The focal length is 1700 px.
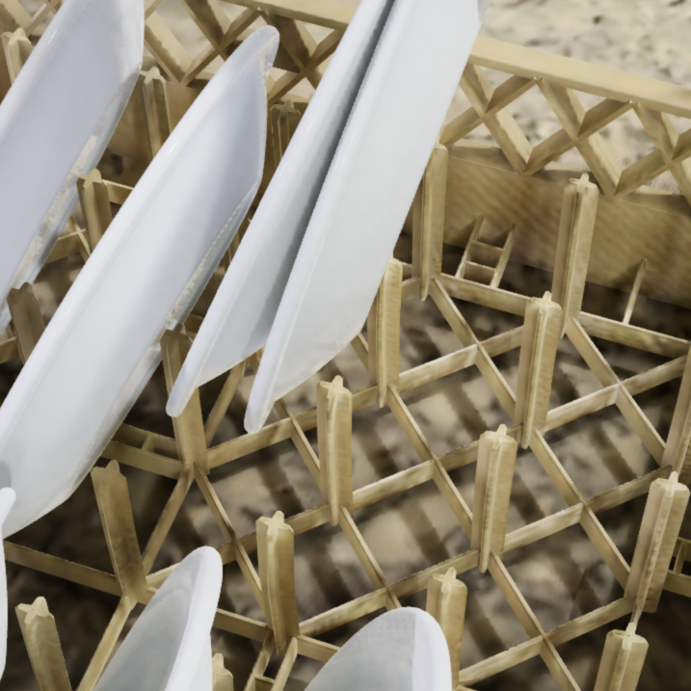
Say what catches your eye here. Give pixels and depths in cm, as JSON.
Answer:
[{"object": "white plate", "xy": [189, 230], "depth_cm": 47.9}, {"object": "beige dish rack", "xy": [469, 177], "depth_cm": 68.1}]

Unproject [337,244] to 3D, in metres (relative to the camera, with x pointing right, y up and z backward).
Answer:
(-0.002, 0.027, -0.458)

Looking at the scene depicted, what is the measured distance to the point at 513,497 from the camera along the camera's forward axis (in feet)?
2.103

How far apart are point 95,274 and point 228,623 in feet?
0.609

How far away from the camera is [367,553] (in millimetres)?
599

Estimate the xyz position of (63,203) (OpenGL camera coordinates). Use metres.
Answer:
(-0.100, 0.050, -0.600)

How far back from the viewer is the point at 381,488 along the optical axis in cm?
61.9

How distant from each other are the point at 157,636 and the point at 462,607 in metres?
0.097

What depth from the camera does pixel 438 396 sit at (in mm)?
669

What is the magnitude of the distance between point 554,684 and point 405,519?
0.084 meters

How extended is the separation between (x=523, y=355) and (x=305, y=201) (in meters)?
0.172

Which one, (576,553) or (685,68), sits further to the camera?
(685,68)

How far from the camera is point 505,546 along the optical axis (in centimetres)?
60.8

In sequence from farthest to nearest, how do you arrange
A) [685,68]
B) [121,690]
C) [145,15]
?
[685,68] > [145,15] > [121,690]

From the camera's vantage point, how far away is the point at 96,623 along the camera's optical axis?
60.6cm

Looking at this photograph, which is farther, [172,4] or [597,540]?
[172,4]

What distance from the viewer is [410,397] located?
66.8 centimetres

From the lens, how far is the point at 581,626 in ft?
1.929
